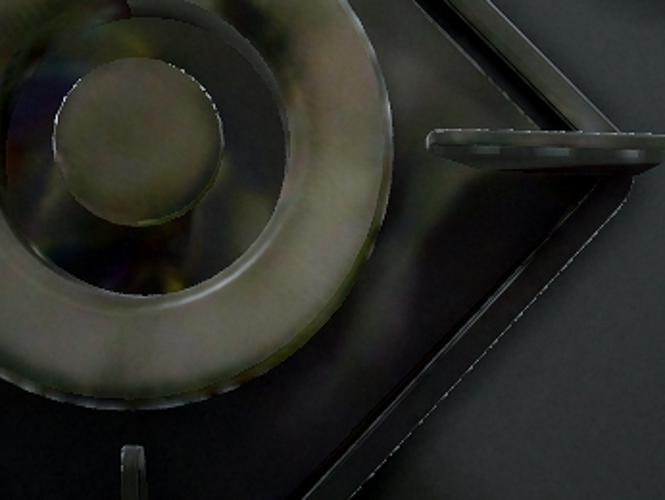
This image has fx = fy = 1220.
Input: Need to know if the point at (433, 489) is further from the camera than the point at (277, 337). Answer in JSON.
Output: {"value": true}
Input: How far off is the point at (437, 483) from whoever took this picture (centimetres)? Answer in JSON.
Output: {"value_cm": 35.6}
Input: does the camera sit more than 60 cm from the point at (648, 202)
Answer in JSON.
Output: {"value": false}
